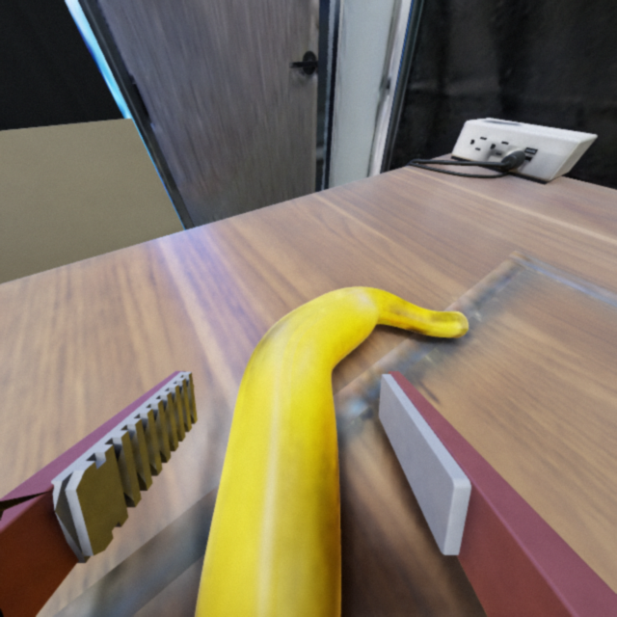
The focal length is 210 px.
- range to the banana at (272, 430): 6.6 cm
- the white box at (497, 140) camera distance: 30.3 cm
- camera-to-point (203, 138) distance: 110.1 cm
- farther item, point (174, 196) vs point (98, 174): Point (174, 196)
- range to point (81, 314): 14.2 cm
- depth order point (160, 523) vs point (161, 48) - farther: Point (161, 48)
